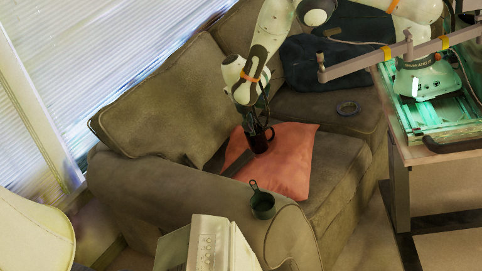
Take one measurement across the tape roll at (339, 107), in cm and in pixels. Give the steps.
True span ≈ 10.8 cm
Edge pixels: (336, 108), (360, 108)
Span in the image = 360 − 336 = 24 px
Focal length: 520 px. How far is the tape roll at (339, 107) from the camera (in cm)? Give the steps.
Distance from the camera = focal length × true span / span in the image = 520 × 10.8 / 24 = 234.0 cm
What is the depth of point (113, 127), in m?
2.000
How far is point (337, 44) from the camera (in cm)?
262.6
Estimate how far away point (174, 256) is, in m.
1.446
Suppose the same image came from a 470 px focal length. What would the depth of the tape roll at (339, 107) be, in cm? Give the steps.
Distance from the camera = focal length × true span / span in the image = 470 × 10.8 / 24 = 211.5 cm
